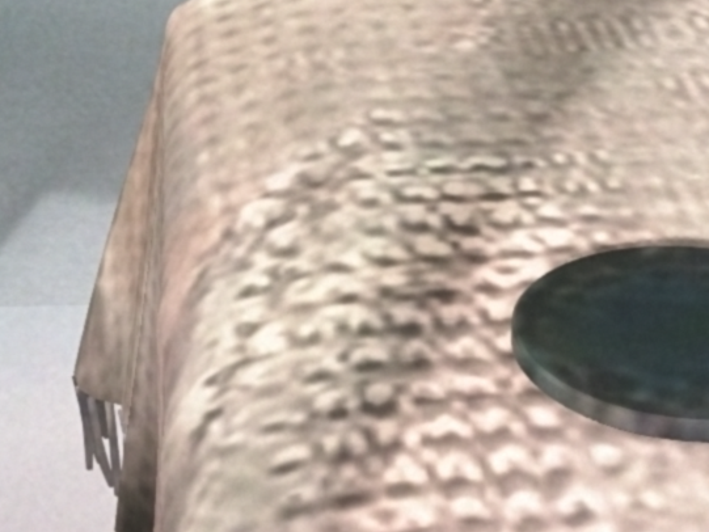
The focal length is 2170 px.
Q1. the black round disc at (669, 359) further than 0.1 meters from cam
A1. yep

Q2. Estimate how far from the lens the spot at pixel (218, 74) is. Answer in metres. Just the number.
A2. 0.46

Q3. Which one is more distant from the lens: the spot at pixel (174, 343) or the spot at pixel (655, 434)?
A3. spot at pixel (174, 343)

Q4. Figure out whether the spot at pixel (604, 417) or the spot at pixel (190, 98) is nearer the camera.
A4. spot at pixel (604, 417)

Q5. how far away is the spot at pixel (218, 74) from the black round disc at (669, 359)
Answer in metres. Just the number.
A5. 0.16

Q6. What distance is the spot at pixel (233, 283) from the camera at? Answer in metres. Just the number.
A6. 0.38

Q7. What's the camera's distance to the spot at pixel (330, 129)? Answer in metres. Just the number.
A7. 0.42

